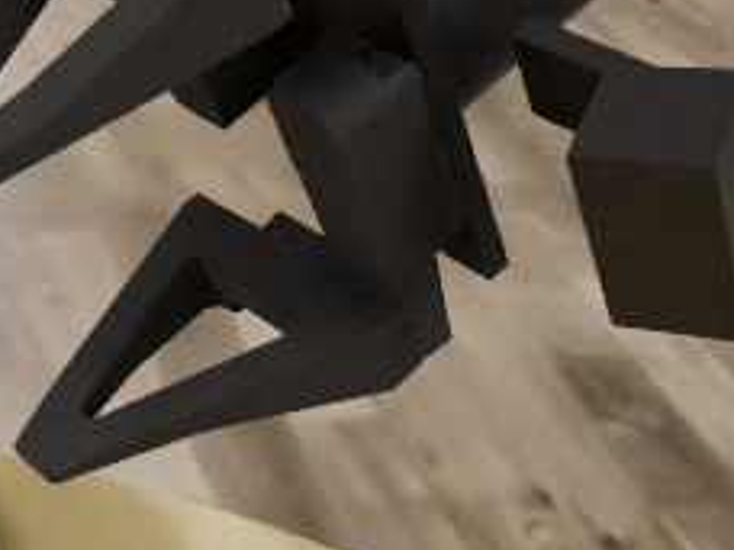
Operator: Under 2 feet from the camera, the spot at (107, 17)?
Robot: Yes.
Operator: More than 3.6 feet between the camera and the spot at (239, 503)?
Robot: Yes.
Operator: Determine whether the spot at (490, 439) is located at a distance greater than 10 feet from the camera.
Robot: No.
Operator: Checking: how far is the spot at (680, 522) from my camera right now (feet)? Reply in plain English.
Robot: The spot at (680, 522) sits 5.5 feet from the camera.
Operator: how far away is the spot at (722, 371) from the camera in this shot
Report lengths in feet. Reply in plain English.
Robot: The range from the camera to the spot at (722, 371) is 6.2 feet.
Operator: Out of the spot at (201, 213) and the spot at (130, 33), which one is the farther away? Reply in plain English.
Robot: Out of the spot at (201, 213) and the spot at (130, 33), the one further from the camera is the spot at (201, 213).
